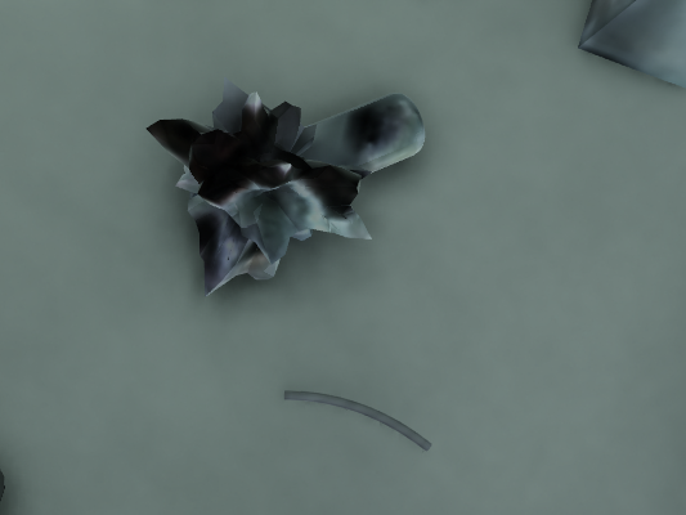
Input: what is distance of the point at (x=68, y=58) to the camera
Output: 37.8 centimetres
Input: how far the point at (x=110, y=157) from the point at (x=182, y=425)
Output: 11.7 centimetres
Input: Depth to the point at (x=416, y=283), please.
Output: 37.3 centimetres
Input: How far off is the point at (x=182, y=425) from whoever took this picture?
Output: 35.0 centimetres
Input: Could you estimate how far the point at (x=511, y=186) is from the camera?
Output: 38.6 centimetres
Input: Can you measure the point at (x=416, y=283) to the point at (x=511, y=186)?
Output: 6.3 centimetres
